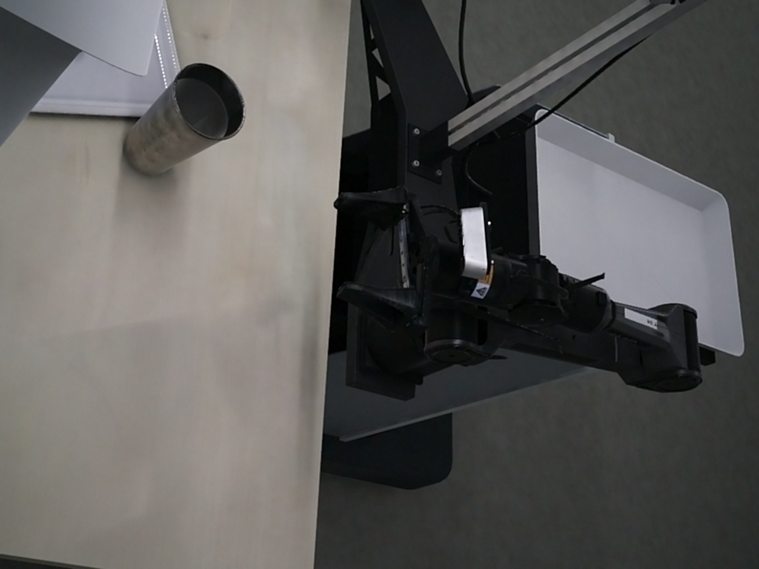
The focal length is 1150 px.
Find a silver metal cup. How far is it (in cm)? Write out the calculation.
Position in the image: (205, 107)
Edges: (166, 88), (198, 153)
Apparent size = sqrt((198 - 166)^2 + (153 - 88)^2) = 72 px
Actual size: about 7.9 cm
Distance from the camera = focal length * actual size / apparent size = 1150 * 7.9 / 72 = 126.2 cm
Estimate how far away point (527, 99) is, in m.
1.420
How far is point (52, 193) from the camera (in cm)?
125.8
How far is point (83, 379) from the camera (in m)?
1.218
